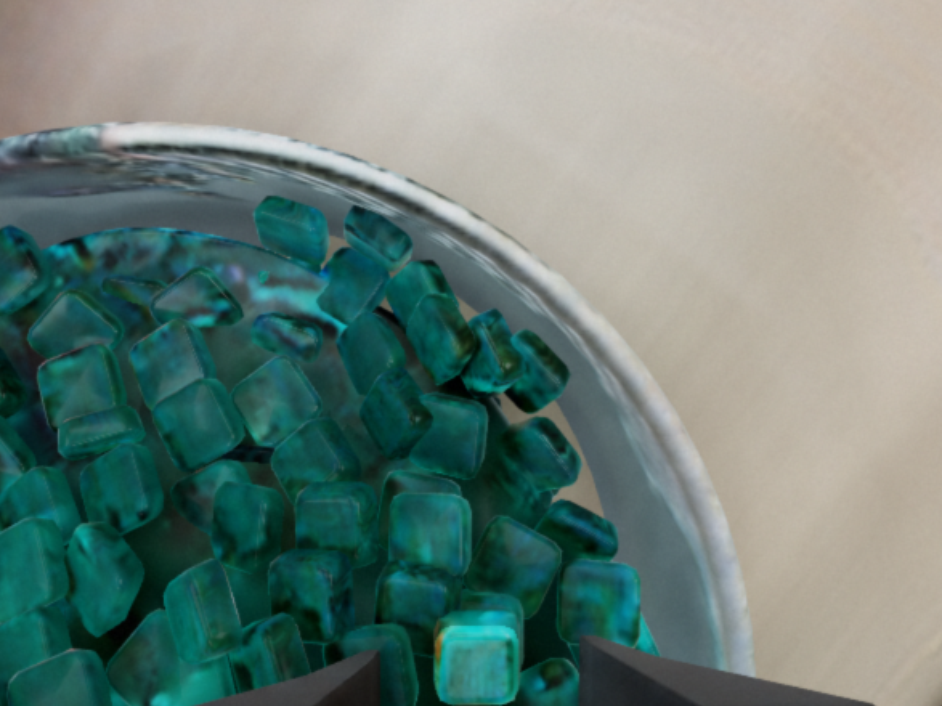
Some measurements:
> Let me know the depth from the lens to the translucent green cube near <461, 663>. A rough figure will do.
16 cm
